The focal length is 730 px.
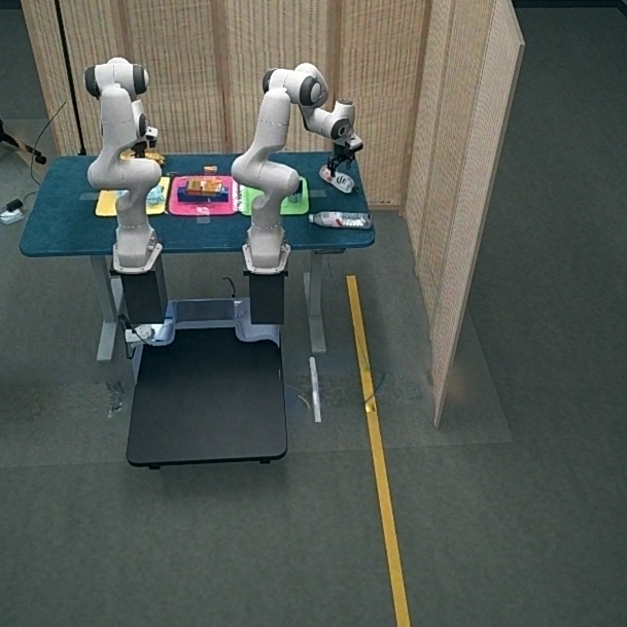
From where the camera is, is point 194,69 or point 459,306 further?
point 194,69

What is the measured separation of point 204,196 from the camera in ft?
10.146

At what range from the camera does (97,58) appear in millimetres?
3682

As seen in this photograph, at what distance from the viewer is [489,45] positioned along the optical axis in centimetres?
250.7

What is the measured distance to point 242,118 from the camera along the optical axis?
146.68 inches

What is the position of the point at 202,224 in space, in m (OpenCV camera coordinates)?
(-0.457, -0.364, 3.003)

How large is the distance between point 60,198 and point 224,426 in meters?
1.205

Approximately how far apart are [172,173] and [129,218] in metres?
0.648

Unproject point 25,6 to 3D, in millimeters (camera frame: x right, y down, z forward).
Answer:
(-1392, -1482, 3533)

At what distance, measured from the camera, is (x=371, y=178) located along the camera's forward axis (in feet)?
13.553

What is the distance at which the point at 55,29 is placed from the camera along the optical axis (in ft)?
11.810

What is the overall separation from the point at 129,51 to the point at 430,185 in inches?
64.41

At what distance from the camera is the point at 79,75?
12.326 ft

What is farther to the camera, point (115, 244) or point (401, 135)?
point (401, 135)

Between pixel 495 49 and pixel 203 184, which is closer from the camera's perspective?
pixel 495 49

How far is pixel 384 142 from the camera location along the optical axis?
3.977 meters

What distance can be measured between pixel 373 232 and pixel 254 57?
3.848ft
